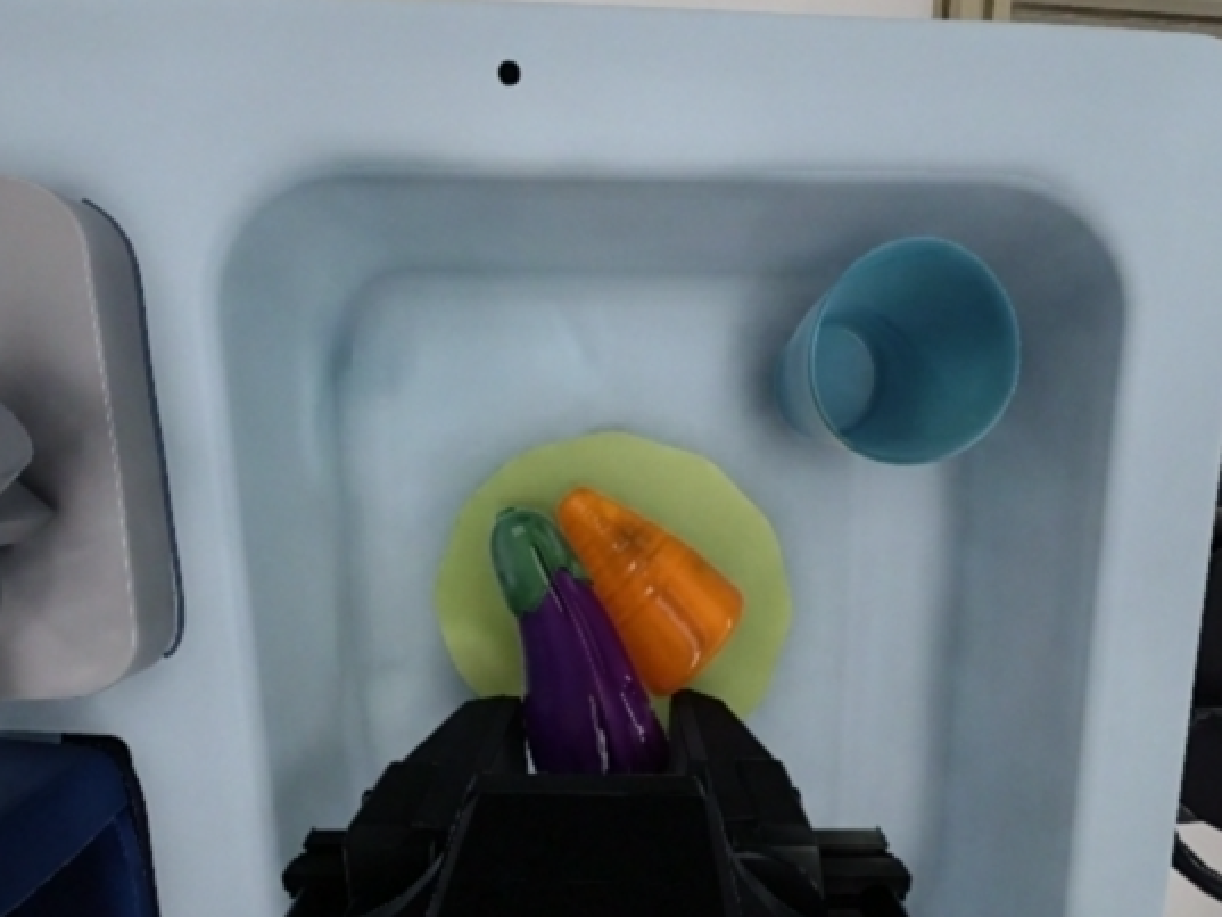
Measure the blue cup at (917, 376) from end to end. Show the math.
Actual span ≈ 4.2 cm
Edges: (830, 289), (980, 439)
Span in the image = √((980 − 830)² + (439 − 289)²) = 212 px
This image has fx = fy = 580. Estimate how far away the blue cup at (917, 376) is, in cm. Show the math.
Depth = focal length × actual span / span in the image = 580 × 4.2 / 212 = 11.5 cm
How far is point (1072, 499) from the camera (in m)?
0.113
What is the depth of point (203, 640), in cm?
10.0
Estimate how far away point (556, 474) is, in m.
0.142
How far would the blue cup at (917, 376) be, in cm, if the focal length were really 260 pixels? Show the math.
Depth = focal length × actual span / span in the image = 260 × 4.2 / 212 = 5.2 cm
